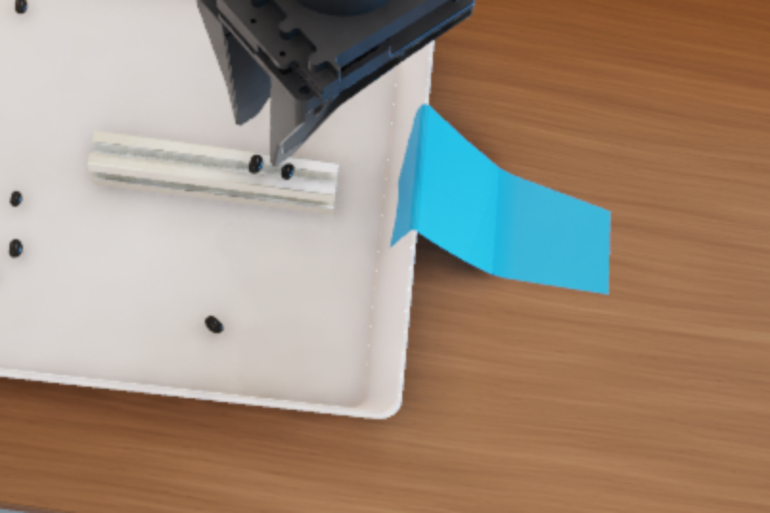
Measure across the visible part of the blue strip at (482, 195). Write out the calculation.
Physical size ≈ 11.7 cm
Edges: (400, 174), (608, 228)
Size in pixels = √((608 - 400)² + (228 - 174)²) = 215 px
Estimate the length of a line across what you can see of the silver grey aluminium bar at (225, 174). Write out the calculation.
Physical size ≈ 12.1 cm
Edges: (90, 156), (335, 189)
Size in pixels = √((335 - 90)² + (189 - 156)²) = 247 px
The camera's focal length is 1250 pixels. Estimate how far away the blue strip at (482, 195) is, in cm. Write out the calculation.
Distance = focal length · physical size / size in pixels = 1250 · 11.7 / 215 = 68.0 cm
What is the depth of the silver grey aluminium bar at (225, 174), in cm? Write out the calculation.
Distance = focal length · physical size / size in pixels = 1250 · 12.1 / 247 = 61.2 cm
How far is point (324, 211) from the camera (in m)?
0.642
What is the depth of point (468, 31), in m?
0.708
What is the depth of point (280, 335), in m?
0.616
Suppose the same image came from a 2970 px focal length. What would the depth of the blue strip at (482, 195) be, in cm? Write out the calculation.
Distance = focal length · physical size / size in pixels = 2970 · 11.7 / 215 = 161.6 cm
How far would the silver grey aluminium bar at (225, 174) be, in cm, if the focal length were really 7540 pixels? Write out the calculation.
Distance = focal length · physical size / size in pixels = 7540 · 12.1 / 247 = 369.4 cm
